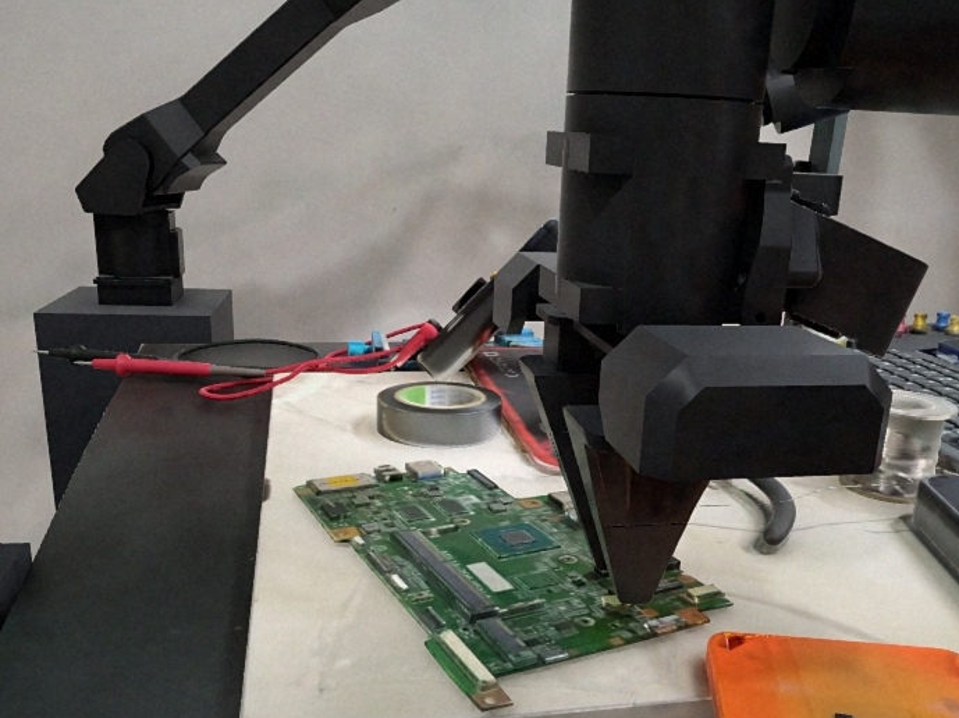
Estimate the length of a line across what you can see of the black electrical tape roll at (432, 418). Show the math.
True size ≈ 6.8 cm
Edge pixels: (375, 414), (502, 414)
Size in pixels = 502 − 375 = 127 px
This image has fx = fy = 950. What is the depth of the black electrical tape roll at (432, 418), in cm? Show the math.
Distance from the camera = focal length × true size ÷ size in pixels = 950 × 6.8 ÷ 127 = 50.9 cm
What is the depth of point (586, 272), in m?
0.274
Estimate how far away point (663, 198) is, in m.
0.259
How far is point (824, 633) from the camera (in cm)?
32.7
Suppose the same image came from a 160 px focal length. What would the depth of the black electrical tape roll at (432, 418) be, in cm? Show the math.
Distance from the camera = focal length × true size ÷ size in pixels = 160 × 6.8 ÷ 127 = 8.6 cm
